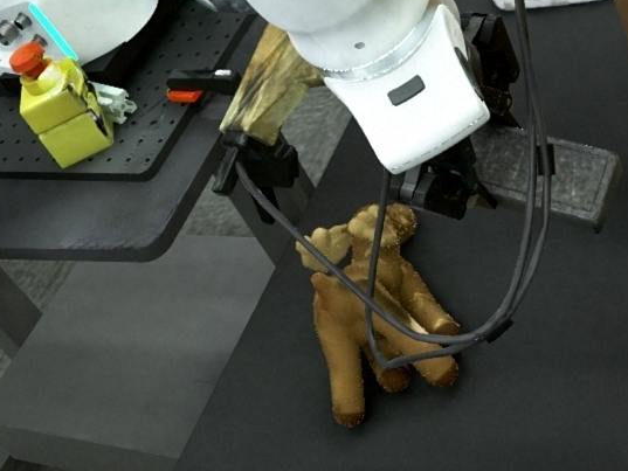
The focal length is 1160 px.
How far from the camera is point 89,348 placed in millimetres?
1962

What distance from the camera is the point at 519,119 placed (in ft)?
3.679

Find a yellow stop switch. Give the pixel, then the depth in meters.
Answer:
[46, 99], 1.129 meters

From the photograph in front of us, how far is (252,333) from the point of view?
42.59 inches

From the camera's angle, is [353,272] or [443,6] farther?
[353,272]

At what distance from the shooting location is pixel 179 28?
1274mm

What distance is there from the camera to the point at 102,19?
47.24 inches

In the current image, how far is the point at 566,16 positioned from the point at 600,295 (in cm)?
38.3

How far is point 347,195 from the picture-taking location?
3.795 ft

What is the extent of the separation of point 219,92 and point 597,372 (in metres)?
0.456

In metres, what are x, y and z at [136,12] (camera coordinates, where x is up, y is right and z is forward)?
(0.237, -0.189, 1.218)

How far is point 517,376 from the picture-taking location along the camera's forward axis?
916 mm

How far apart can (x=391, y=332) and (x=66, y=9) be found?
513mm

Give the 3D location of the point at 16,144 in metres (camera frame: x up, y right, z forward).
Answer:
(0.099, -0.322, 1.254)

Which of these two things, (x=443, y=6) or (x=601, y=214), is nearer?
(x=443, y=6)

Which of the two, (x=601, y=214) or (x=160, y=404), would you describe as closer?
(x=601, y=214)

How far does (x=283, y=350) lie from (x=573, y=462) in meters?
0.302

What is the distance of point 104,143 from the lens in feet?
3.817
